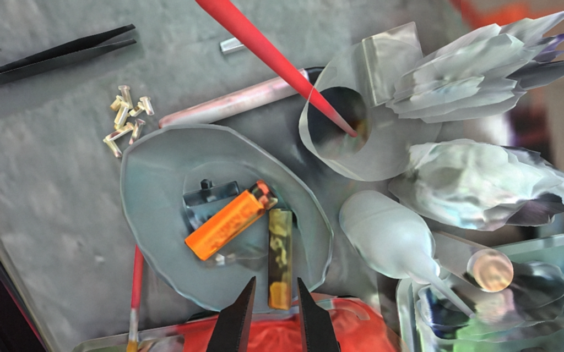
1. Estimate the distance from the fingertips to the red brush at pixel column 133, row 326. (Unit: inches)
I estimate 5.5 in.
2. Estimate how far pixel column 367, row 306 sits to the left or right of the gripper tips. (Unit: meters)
From here, 0.082 m right.
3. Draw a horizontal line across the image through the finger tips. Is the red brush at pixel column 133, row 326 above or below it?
In the image, the red brush at pixel column 133, row 326 is below the finger tips.
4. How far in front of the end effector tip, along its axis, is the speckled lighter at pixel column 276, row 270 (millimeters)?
15 mm ahead.
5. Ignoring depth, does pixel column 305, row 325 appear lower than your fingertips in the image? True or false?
True.
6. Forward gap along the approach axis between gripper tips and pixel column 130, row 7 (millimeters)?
43 mm in the pointing direction.
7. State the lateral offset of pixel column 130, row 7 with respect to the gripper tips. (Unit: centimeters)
Best guess: 10.6 cm left.
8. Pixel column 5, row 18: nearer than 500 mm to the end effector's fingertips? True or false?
true
